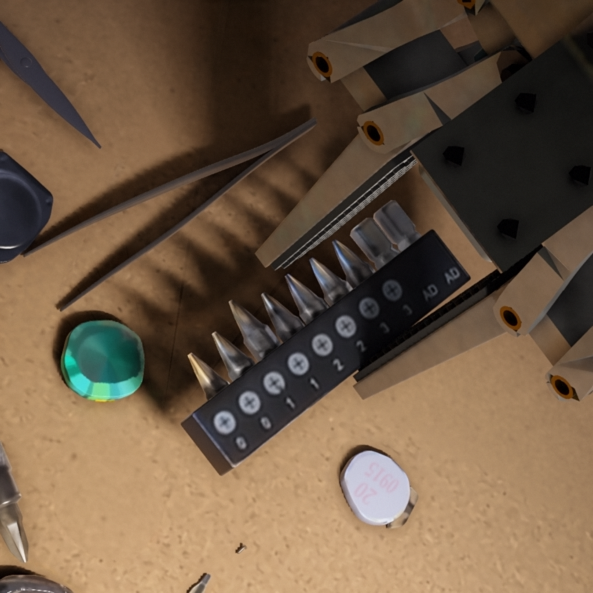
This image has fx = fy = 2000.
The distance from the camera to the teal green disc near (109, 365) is fifty centimetres.
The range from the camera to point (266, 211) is fifty-four centimetres.
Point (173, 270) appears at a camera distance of fifty-two centimetres.
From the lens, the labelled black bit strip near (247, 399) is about forty-eight centimetres away.
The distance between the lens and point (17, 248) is fifty centimetres.
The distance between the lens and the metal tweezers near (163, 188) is fifty-two centimetres.
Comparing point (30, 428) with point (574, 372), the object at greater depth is point (30, 428).
